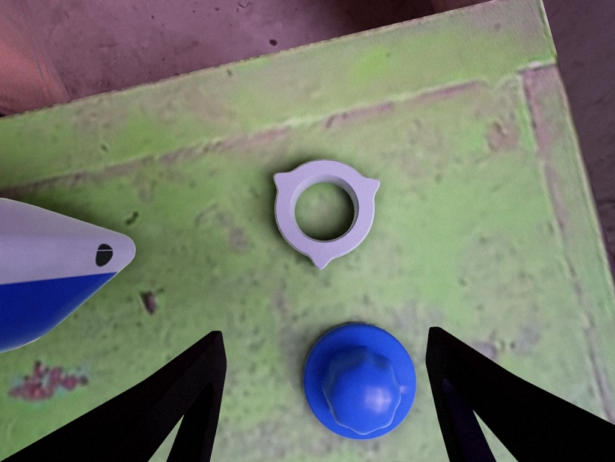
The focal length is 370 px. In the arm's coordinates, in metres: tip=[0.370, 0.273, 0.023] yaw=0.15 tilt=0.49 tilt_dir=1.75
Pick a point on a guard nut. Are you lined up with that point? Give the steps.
Guard nut: pixel (319, 174)
Where the gripper would land: (325, 308)
Error right in the image: about -0.001 m
Error up in the image: about 0.066 m
Image right, in the arm's axes = (cos(yaw), sin(yaw)) = (cos(0.15), sin(0.15)) = (0.989, 0.149)
Image up, in the arm's axes = (-sin(yaw), cos(yaw)) = (-0.149, 0.989)
Move = error right * image right + error up * image up = -0.001 * (0.989, 0.149) + 0.066 * (-0.149, 0.989) = (-0.011, 0.065) m
New position = tip + move = (0.370, 0.273) + (-0.011, 0.065) = (0.359, 0.338) m
Distance to move = sqrt((-0.011)^2 + 0.065^2) = 0.066 m
Lined up (within 0.02 m)? 0.066 >= 0.02, so no
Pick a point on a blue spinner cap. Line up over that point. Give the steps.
Blue spinner cap: pixel (368, 385)
Where the gripper would land: (325, 308)
Error right in the image: about 0.018 m
Error up in the image: about -0.029 m
Image right, in the arm's axes = (cos(yaw), sin(yaw)) = (cos(0.15), sin(0.15)) = (0.989, 0.149)
Image up, in the arm's axes = (-sin(yaw), cos(yaw)) = (-0.149, 0.989)
Move = error right * image right + error up * image up = 0.018 * (0.989, 0.149) + (-0.029) * (-0.149, 0.989) = (0.022, -0.026) m
New position = tip + move = (0.370, 0.273) + (0.022, -0.026) = (0.392, 0.247) m
Distance to move = sqrt(0.022^2 + (-0.026)^2) = 0.034 m
Lined up before moving (within 0.02 m)? 0.034 >= 0.02, so no
